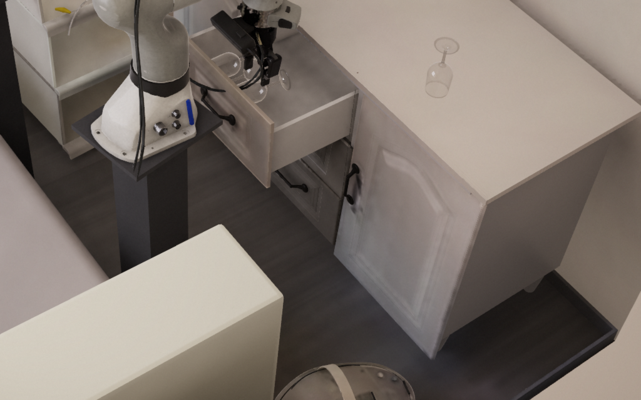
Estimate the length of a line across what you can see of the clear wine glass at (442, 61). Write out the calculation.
Real size: about 13.8 cm
Edges: (434, 97), (449, 37)
Apparent size = sqrt((449 - 434)^2 + (97 - 37)^2) = 62 px
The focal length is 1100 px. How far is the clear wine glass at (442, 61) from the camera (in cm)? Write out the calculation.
Distance from the camera = focal length * real size / apparent size = 1100 * 13.8 / 62 = 244.8 cm
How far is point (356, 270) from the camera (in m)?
2.82
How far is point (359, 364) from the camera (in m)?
2.45
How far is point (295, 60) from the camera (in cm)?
271.8
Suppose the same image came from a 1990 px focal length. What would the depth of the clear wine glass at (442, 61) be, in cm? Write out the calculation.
Distance from the camera = focal length * real size / apparent size = 1990 * 13.8 / 62 = 442.9 cm
